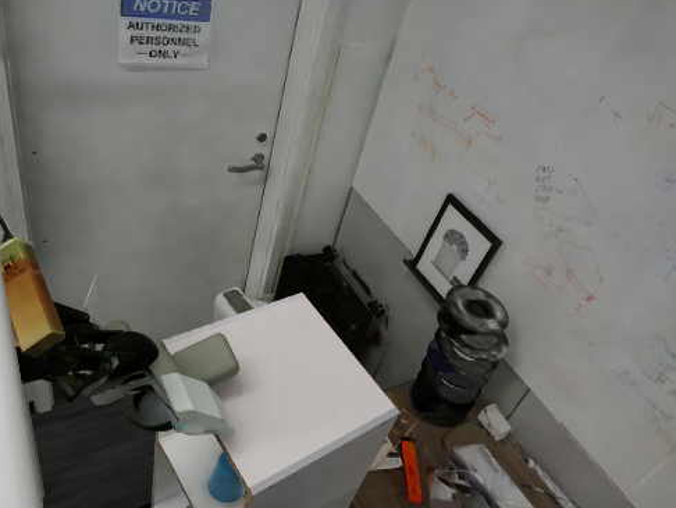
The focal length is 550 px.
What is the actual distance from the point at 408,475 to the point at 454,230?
2.608 ft

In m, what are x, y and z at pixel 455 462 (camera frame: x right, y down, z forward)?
(0.358, 0.636, 1.685)

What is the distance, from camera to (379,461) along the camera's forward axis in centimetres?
165.0

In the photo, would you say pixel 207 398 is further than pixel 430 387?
No

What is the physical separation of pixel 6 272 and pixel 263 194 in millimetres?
1791

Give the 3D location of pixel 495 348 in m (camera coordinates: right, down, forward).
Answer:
(0.467, 0.280, 1.633)

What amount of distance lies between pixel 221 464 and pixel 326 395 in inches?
10.30

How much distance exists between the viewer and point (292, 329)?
103.9 centimetres

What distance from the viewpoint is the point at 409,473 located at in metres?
1.63

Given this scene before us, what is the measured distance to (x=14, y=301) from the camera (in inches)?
22.26

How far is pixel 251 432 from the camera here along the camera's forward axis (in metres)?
0.86

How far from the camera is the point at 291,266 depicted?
94.65 inches

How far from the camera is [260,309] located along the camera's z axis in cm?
105.6

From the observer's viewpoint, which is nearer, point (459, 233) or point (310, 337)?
point (310, 337)

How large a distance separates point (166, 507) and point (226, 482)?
395 mm

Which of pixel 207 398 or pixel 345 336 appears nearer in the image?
pixel 207 398

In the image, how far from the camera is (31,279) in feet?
1.88
